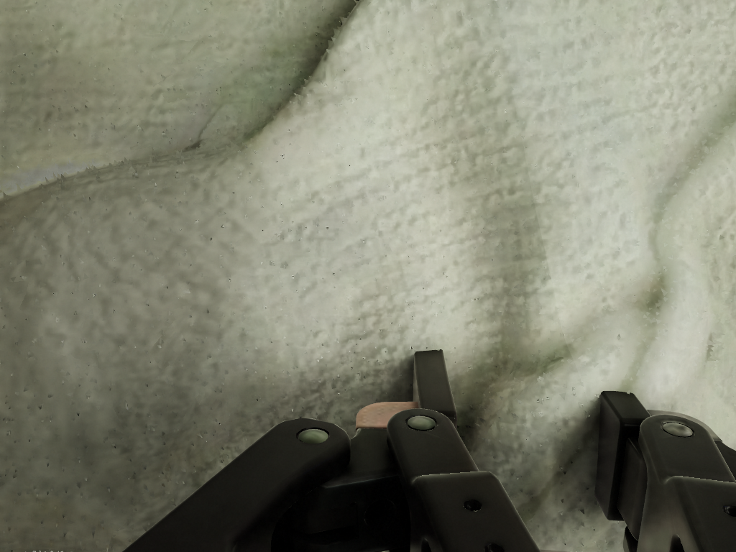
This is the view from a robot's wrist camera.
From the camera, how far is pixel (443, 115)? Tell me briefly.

Looks like 0.15 metres.

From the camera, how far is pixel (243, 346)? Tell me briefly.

Looks like 0.15 metres.

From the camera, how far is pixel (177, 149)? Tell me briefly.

Looks like 0.15 metres.

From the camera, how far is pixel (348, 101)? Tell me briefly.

Looks like 0.14 metres.

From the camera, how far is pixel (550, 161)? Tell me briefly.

Looks like 0.15 metres.

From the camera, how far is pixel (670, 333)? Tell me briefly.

Looks like 0.14 metres.

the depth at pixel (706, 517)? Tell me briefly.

Around 0.09 metres.

